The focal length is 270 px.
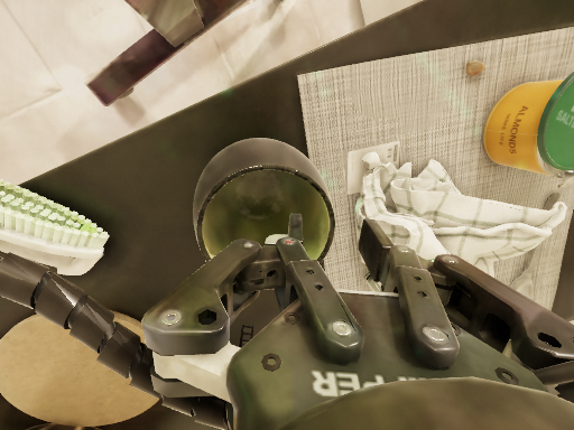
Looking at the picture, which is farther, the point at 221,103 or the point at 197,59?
the point at 197,59

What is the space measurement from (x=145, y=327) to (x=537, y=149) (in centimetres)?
31.3

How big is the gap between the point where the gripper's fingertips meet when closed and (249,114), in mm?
137

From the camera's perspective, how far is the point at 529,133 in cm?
23.7

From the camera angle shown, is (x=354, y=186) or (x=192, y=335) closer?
(x=192, y=335)

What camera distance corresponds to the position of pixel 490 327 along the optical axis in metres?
0.108

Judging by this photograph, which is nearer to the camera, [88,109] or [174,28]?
[174,28]

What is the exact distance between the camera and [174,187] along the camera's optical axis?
258 millimetres

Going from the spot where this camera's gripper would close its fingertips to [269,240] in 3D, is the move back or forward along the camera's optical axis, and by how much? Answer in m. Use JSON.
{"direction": "back", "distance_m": 0.037}

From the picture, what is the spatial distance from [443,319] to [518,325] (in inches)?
1.25

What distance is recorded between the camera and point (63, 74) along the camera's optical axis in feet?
2.660

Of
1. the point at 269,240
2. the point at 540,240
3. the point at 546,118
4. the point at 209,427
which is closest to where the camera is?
the point at 269,240

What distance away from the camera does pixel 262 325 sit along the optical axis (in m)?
0.338

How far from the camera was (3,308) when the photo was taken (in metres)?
0.276

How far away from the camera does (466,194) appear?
311 millimetres

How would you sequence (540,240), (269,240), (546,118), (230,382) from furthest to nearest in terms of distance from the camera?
(540,240) → (546,118) → (269,240) → (230,382)

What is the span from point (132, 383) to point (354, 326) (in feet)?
0.256

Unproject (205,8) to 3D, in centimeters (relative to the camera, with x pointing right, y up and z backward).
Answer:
(-21.1, 53.7, -70.2)

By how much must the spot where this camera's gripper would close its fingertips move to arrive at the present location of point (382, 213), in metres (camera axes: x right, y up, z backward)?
(0.063, 0.011, -0.082)

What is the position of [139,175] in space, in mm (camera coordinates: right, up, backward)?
(-136, 37, -249)

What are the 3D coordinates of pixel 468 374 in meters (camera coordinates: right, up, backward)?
(0.047, -0.041, -0.070)

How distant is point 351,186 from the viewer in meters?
0.283

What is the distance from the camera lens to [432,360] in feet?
0.229

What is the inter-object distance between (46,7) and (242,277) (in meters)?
1.086

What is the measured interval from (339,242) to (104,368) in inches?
12.13

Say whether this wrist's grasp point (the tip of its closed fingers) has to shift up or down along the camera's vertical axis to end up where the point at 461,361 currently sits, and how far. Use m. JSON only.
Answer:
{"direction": "down", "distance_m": 0.031}

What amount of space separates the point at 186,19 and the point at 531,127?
673 mm
